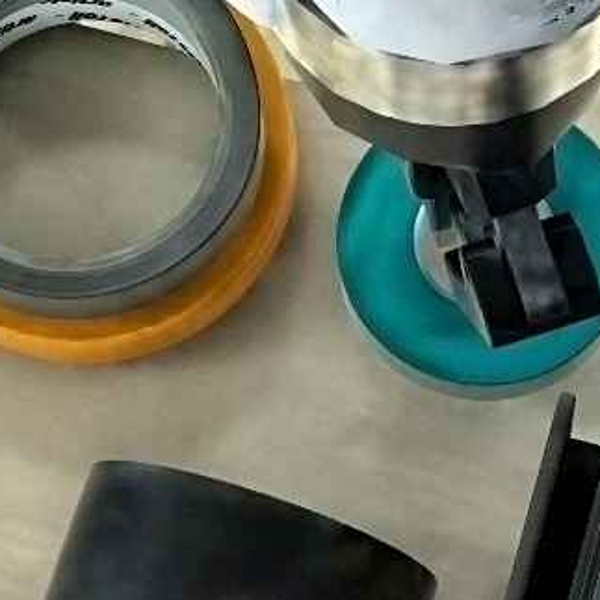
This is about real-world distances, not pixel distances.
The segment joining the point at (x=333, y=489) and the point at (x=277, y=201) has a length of 7.4 centimetres.
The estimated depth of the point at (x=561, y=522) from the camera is 74.5 centimetres.
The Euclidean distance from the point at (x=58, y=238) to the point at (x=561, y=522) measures 32.3 centimetres.
